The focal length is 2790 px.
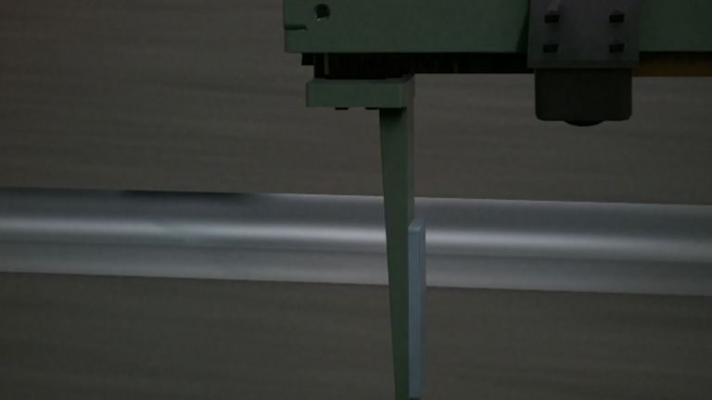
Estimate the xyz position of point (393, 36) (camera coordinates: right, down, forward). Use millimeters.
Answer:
(10, -42, 711)

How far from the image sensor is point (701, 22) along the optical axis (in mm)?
704

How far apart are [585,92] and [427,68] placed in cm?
6.2

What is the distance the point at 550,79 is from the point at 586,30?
0.02 meters

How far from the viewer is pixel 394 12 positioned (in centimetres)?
71.1

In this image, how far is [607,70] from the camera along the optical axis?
0.68 meters

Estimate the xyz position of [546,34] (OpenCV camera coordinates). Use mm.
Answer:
(47, -41, 687)

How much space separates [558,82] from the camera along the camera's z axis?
680 millimetres

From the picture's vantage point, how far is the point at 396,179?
28.53 inches

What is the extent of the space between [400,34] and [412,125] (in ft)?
0.12

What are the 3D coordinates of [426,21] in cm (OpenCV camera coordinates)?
(1.8, -4.5, 71.0)

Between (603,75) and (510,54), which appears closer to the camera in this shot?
(603,75)

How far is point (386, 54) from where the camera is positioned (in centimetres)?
73.0

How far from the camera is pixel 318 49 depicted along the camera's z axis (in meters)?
0.71

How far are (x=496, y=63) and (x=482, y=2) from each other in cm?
2.4

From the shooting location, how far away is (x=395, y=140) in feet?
2.37

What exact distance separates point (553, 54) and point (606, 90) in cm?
1.6

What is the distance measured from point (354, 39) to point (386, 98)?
0.057ft

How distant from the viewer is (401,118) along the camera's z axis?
28.45 inches
